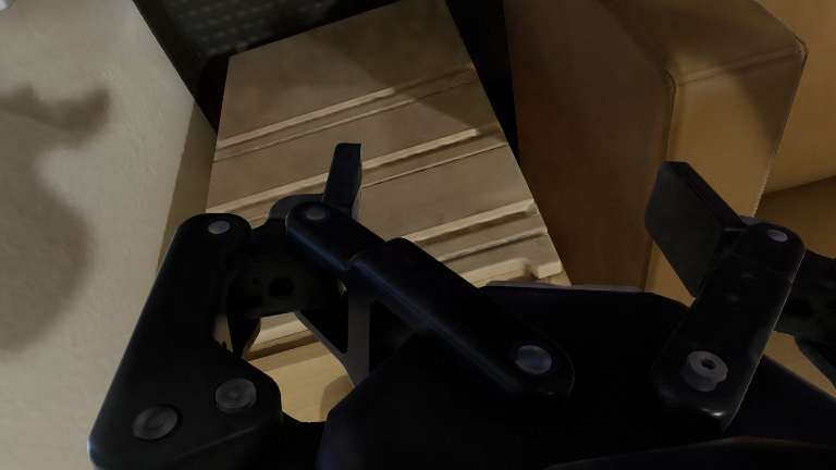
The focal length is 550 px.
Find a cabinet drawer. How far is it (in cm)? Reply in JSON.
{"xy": [327, 85], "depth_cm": 82.8}
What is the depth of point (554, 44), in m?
0.714
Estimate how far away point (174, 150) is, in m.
0.863
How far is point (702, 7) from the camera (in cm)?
46.4
